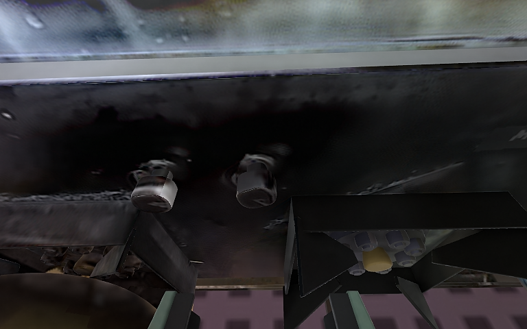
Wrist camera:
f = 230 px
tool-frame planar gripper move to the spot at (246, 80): Left 11 mm, then up 78 mm
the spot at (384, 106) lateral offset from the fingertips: Right 91 mm
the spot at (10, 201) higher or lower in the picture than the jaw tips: Higher
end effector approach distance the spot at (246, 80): 100 mm
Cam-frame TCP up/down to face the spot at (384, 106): Up
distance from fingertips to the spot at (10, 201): 322 mm
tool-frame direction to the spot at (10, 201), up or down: Down
